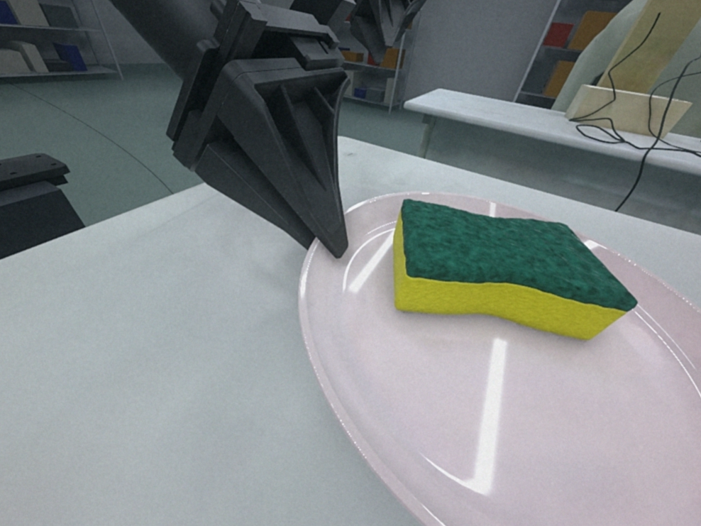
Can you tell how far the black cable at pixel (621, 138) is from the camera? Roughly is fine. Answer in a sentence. From the viewpoint of this photo, the black cable at pixel (621, 138) is 0.68 m away.
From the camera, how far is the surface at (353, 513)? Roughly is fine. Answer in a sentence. The surface at (353, 513) has a depth from the camera of 0.11 m.
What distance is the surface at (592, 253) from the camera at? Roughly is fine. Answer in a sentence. The range from the camera to the surface at (592, 253) is 0.12 m.
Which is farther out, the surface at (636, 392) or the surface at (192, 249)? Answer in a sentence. Between the surface at (192, 249) and the surface at (636, 392), the one that lies farther from the camera is the surface at (192, 249).
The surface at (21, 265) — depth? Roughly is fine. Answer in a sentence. From the lens, the surface at (21, 265) is about 0.19 m away.
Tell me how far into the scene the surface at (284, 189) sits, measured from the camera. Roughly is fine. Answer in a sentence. The surface at (284, 189) has a depth from the camera of 0.12 m.
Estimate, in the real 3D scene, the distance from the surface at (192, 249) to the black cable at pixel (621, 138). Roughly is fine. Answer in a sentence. The distance from the surface at (192, 249) to the black cable at pixel (621, 138) is 1.00 m.
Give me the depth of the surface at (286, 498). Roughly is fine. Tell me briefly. The surface at (286, 498) is at a depth of 0.11 m.
